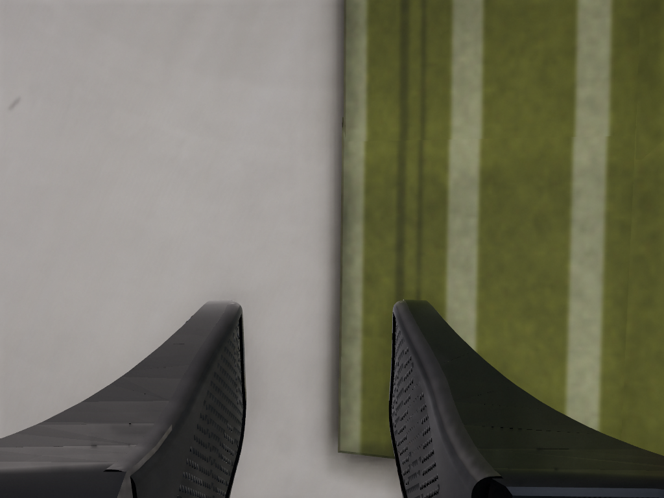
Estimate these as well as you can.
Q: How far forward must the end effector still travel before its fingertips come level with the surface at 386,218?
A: 42mm.
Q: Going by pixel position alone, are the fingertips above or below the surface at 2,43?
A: Below.
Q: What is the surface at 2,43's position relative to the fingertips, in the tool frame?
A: 83mm to the left, then 41mm up, then 83mm forward.
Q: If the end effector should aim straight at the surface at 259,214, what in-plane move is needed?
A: 15mm to the left, then 5mm up.
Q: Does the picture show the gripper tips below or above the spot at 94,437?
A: Above.
